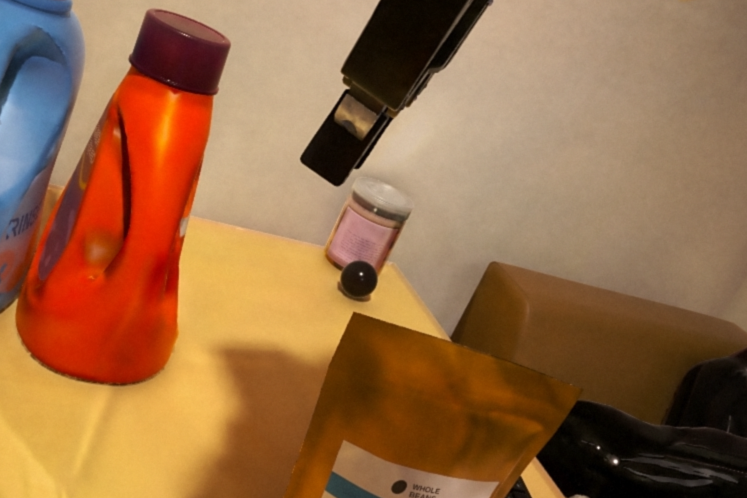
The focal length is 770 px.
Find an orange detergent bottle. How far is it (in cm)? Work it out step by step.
Location: (102, 269)
Edges: (75, 377), (180, 90)
Size in the image = sqrt((180 - 75)^2 + (377 - 90)^2) = 306 px
Physical size: about 24.5 cm
Depth = focal length * physical size / size in the image = 770 * 24.5 / 306 = 61.7 cm
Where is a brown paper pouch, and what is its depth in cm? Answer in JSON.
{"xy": [468, 416], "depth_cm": 46.9}
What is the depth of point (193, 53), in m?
0.593
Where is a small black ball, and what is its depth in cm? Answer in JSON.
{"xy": [362, 275], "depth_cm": 95.5}
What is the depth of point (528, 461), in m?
0.493
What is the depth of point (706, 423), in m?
1.070
